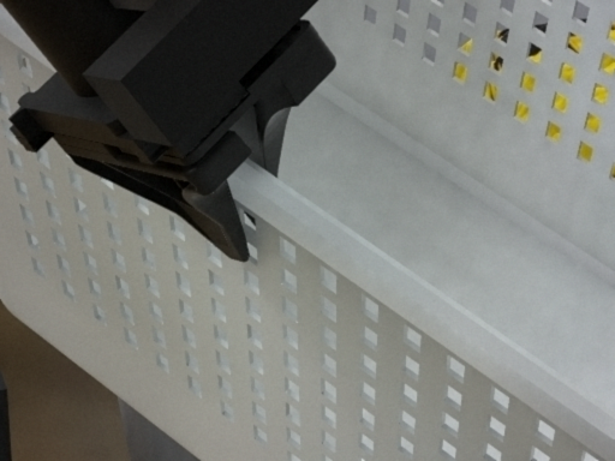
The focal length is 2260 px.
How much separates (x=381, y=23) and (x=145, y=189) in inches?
11.70

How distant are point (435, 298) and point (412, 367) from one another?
0.283 meters

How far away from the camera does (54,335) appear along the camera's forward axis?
3.230ft

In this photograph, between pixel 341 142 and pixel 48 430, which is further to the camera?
pixel 48 430

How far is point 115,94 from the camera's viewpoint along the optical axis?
62.8 cm

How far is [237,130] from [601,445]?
16.3cm

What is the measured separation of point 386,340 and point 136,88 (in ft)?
0.605

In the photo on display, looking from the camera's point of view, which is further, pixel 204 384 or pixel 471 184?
pixel 471 184

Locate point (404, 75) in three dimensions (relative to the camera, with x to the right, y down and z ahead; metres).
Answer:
(0.046, -0.073, 1.063)

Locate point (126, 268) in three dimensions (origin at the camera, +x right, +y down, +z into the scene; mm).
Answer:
(-71, 15, 884)

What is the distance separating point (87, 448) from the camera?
71.99 inches

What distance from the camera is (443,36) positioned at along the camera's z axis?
1.031m

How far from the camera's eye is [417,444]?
803mm

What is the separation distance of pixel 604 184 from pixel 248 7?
406 millimetres

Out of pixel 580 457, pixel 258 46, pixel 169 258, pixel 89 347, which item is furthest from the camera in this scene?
pixel 89 347

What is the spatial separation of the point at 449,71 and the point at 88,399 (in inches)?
34.87

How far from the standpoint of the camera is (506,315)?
3.369ft

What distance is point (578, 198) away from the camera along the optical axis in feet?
3.360

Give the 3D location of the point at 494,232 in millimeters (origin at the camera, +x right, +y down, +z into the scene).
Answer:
(88, 1, 1058)

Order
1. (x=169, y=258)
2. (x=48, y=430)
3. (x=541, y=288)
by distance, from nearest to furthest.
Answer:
(x=169, y=258), (x=541, y=288), (x=48, y=430)

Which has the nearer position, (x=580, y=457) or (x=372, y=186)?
(x=580, y=457)

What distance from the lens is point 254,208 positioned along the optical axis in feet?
2.483

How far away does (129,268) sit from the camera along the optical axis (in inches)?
34.75
